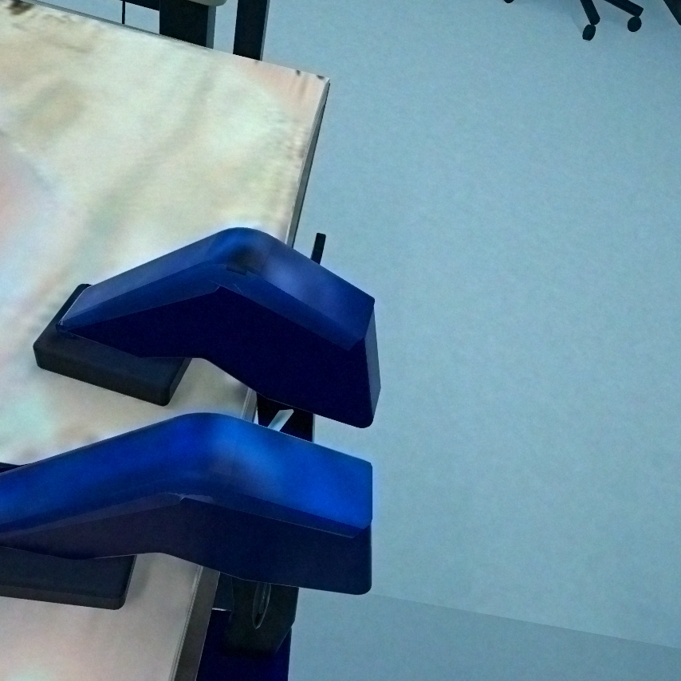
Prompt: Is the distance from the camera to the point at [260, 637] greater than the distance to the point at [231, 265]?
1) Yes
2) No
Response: 1

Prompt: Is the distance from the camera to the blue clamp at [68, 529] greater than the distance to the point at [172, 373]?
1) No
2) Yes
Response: 1

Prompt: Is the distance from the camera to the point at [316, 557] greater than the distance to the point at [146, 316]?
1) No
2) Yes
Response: 1

